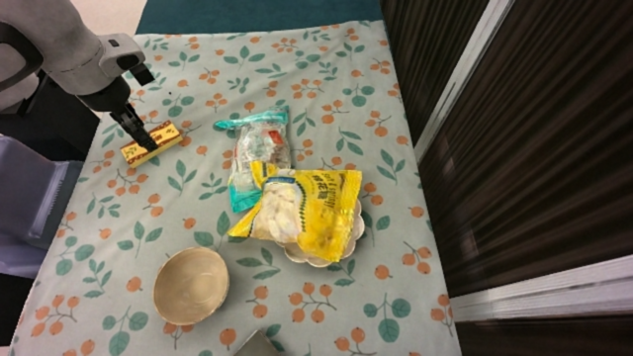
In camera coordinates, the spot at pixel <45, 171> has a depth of 746 millimeters.
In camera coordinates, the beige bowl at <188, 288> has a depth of 507 millimeters.
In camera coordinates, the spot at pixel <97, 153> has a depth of 651 millimeters.
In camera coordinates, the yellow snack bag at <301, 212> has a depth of 503 millimeters.
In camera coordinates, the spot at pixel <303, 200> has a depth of 517 millimeters.
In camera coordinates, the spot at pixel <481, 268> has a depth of 724 millimeters.
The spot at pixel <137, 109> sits 709 millimeters from the camera.
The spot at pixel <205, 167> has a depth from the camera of 627 millimeters.
